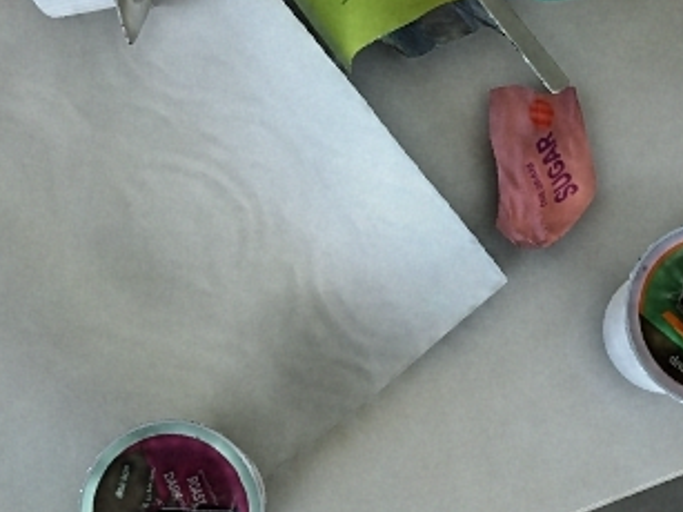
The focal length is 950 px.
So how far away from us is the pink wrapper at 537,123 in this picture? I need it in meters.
0.304 meters
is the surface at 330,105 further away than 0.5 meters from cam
no
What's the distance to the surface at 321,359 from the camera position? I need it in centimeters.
29.8 centimeters
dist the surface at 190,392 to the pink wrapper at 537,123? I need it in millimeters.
138 millimeters
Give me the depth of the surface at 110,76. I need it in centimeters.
31.6 centimeters
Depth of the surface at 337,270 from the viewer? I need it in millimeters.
301 millimeters
